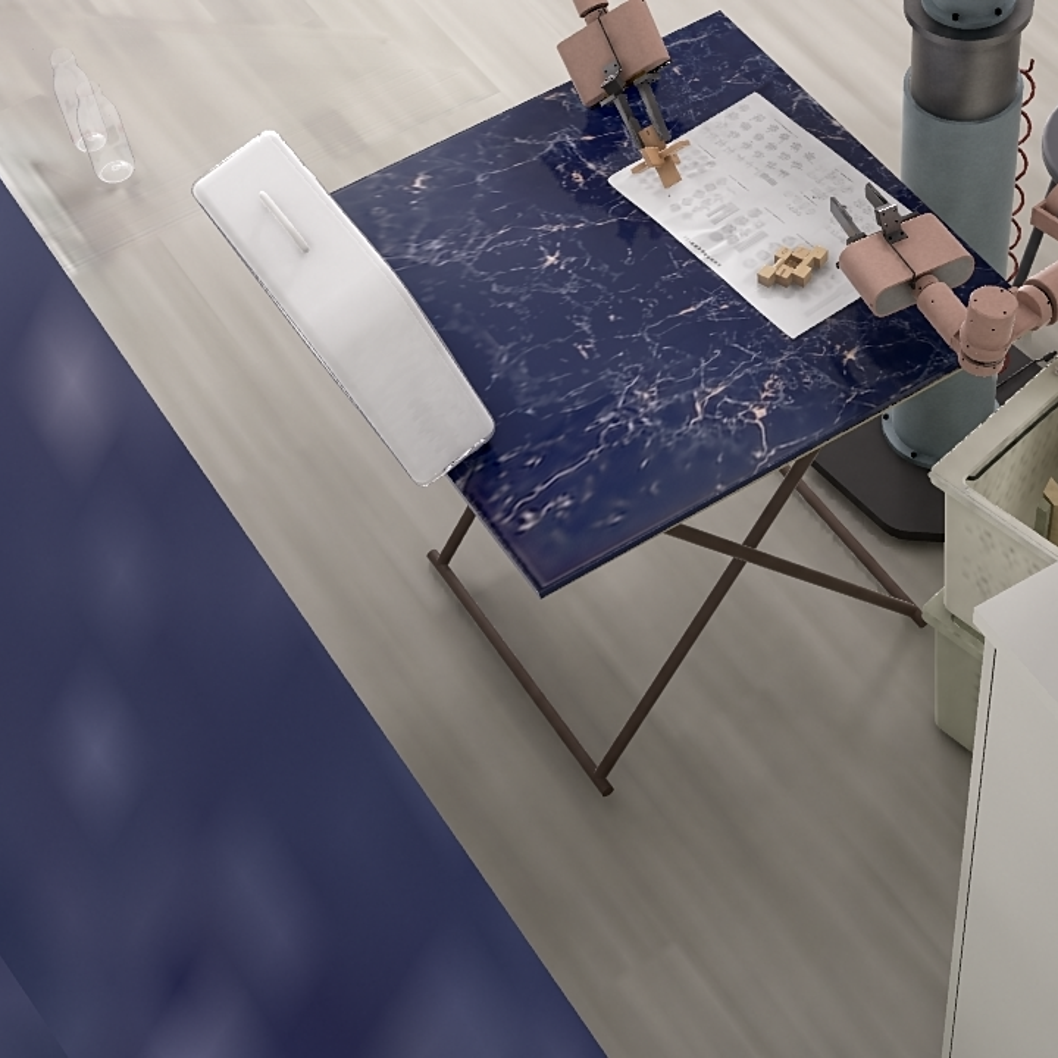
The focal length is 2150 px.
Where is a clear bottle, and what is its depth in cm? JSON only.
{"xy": [96, 130], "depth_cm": 419.2}
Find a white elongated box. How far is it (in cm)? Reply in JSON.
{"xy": [394, 332], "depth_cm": 255.9}
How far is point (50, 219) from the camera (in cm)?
425.5
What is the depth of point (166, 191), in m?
4.289
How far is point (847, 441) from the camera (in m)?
3.766
